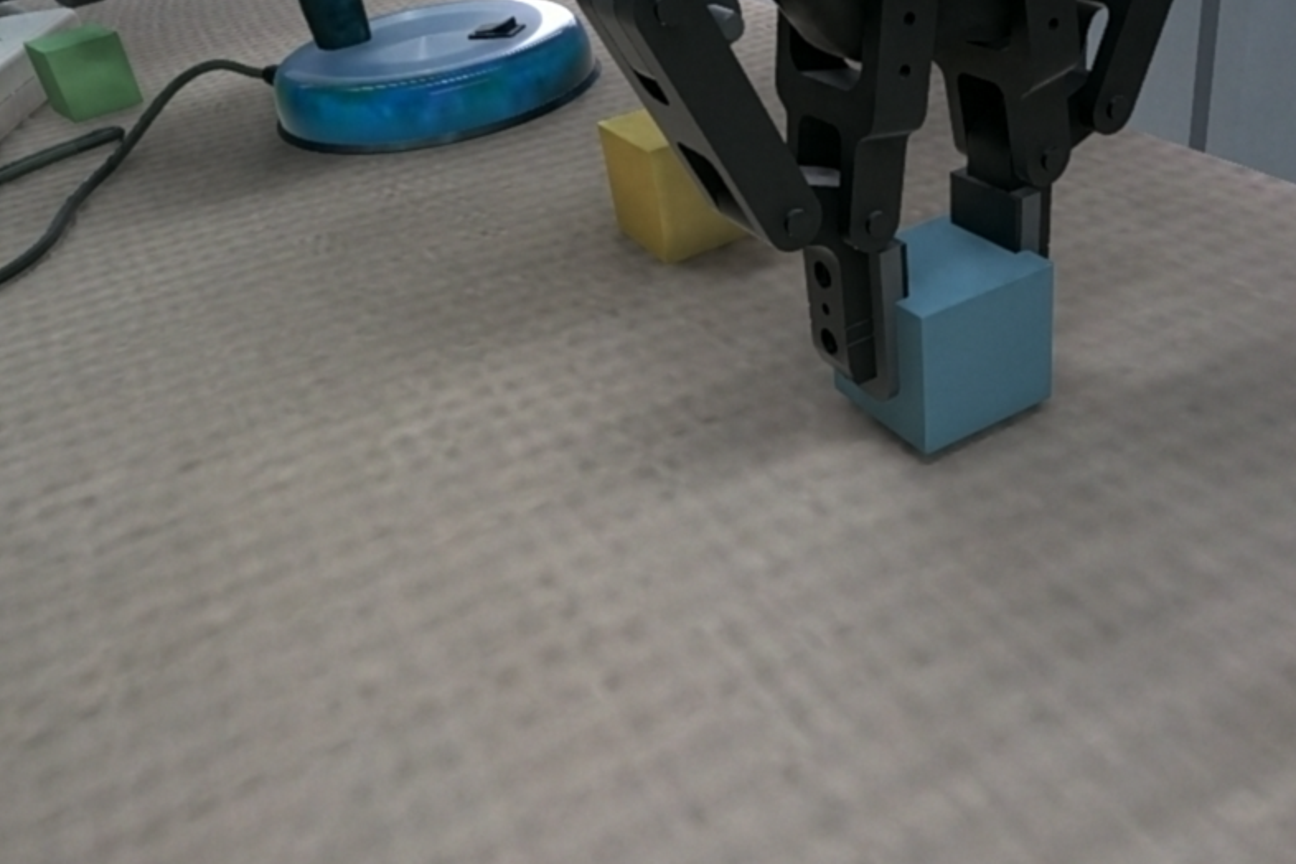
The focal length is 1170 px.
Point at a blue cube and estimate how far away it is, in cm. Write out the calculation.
Pixel: (955, 300)
Opposite edges: (912, 445), (1003, 249)
Apparent span = sqrt((1003 - 912)^2 + (445 - 249)^2) = 216 px
Real span: about 4.7 cm
Depth = focal length * real span / apparent span = 1170 * 4.7 / 216 = 25.5 cm
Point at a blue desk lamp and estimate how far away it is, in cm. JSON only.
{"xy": [422, 101], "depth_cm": 45.6}
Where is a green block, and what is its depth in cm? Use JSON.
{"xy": [93, 70], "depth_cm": 54.9}
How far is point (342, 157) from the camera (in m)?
0.468
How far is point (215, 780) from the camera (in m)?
0.203
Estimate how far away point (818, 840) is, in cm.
17.9
